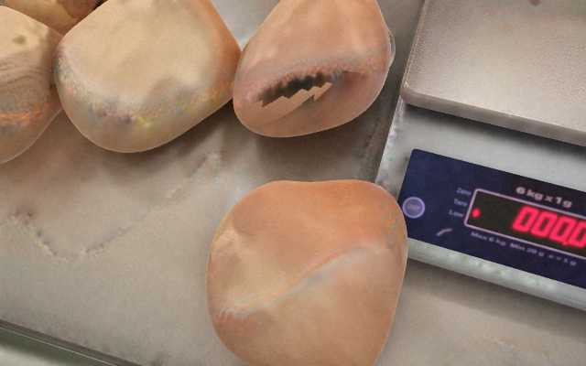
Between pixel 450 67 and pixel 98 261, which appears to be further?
pixel 98 261

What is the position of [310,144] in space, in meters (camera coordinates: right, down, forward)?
(0.016, -0.034, 0.406)

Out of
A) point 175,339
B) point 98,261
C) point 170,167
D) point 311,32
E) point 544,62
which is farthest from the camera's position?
point 170,167

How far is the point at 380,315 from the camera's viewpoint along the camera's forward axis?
268 millimetres

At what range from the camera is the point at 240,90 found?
0.354m

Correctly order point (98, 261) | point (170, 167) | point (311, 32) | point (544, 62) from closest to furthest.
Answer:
point (544, 62) → point (311, 32) → point (98, 261) → point (170, 167)

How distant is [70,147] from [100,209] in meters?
0.071

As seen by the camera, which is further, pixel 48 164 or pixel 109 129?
pixel 48 164

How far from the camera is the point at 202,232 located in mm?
381

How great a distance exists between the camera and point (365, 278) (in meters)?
0.258

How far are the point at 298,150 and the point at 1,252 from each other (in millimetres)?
265

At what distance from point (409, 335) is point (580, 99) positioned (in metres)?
0.195

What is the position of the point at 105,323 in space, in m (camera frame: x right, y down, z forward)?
(-0.145, 0.109, 0.359)

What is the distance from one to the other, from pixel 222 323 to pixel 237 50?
0.233 meters

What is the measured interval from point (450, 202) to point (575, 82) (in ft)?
0.348

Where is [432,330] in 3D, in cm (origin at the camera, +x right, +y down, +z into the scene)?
(10.3, 10.9, 34.0)

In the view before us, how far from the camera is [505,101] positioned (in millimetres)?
286

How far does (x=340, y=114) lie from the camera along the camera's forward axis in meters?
0.347

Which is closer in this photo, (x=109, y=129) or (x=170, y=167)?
(x=109, y=129)

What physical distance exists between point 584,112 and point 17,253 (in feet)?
1.417

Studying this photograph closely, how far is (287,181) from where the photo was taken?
31.9 cm

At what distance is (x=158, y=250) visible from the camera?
1.241 feet

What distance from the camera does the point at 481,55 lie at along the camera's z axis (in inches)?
11.81
